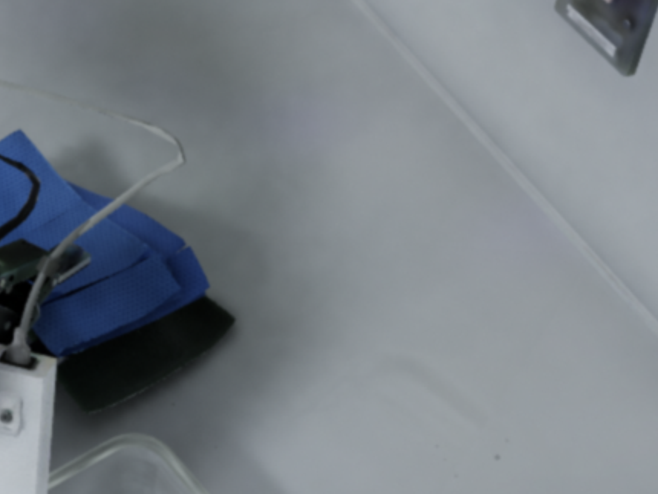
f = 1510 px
Compute the depth of the spot at pixel (482, 474) in camera coordinates. Tell me briefly.
Somewhere near 1047 millimetres.
What's the as-the-crow-flies distance from the spot at pixel (309, 136) to the spot at pixel (265, 110)? Tell me briefly.
Around 45 millimetres.
What's the distance from my viewpoint to the spot at pixel (309, 136)? Tell me briefly.
1240 millimetres.
For this image, determine the depth of the spot at pixel (479, 260). Answer in a sentence.
I'd estimate 1175 millimetres.
the depth at the spot at pixel (265, 110)? Tell me briefly.
1253 millimetres or so.
Distance of the spot at pixel (380, 49) relative to the spot at pixel (479, 260)? Answer in a sentence.
I get 244 millimetres.
How far is the spot at pixel (338, 383) from where the picture was taken? Tell me briefly.
Estimated at 1080 millimetres.
please estimate depth for the spot at pixel (2, 372)
Tell me briefly.
795 millimetres.
